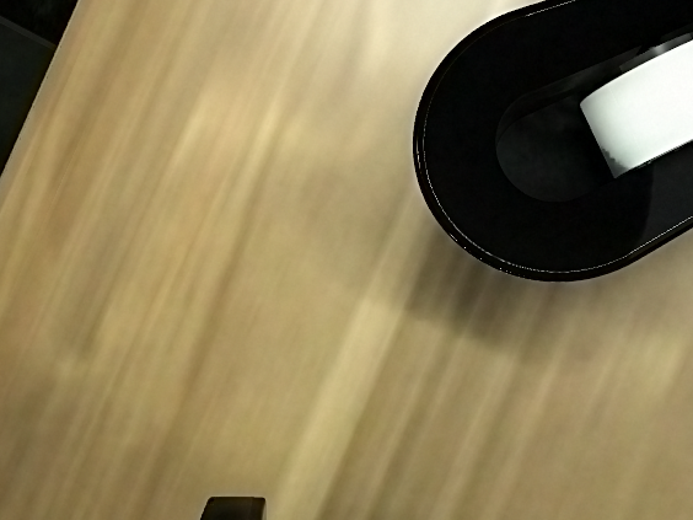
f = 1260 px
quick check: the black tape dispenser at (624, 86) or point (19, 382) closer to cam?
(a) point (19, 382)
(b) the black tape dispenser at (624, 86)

(b) the black tape dispenser at (624, 86)

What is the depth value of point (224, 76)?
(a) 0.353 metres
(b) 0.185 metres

(a) 0.353 metres

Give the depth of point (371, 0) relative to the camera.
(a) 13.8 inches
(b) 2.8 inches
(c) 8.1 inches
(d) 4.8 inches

(a) 13.8 inches

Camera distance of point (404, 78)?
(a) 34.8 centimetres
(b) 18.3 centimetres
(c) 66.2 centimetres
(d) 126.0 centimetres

(a) 34.8 centimetres

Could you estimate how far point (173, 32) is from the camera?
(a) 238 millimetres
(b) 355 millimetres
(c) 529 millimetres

(b) 355 millimetres

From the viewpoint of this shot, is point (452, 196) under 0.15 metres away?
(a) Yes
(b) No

(b) No

